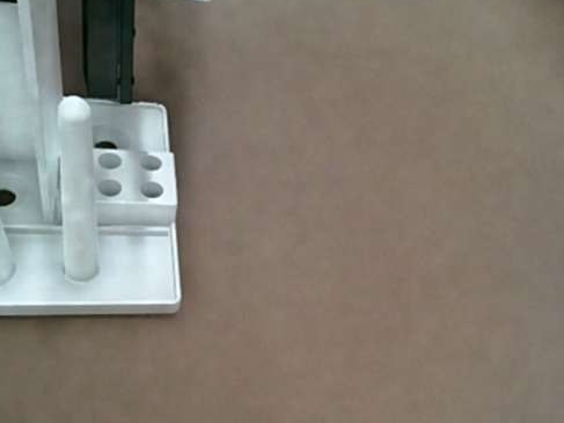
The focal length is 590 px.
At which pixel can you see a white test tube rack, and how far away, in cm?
[66, 231], 16.8 cm

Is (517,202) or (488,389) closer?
(488,389)

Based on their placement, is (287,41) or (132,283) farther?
(287,41)

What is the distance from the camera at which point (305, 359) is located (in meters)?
0.19

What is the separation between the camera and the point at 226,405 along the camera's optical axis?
0.17m

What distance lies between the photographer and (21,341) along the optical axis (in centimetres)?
17.2

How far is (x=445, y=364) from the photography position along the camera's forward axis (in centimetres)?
20.3

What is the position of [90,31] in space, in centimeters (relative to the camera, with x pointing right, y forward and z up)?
(-6.7, 20.7, 6.2)

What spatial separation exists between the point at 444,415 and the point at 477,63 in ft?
0.74

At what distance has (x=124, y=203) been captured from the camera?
0.644 feet

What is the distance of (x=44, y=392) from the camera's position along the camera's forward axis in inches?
6.44

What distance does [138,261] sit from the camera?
0.643 feet

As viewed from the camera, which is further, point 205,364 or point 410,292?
point 410,292

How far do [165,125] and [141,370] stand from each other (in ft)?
0.35

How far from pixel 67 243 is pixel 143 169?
4.6cm

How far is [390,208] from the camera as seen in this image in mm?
250

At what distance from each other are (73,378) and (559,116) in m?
0.28

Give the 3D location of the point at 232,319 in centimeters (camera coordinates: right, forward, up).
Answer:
(-1.7, 19.5, -3.6)
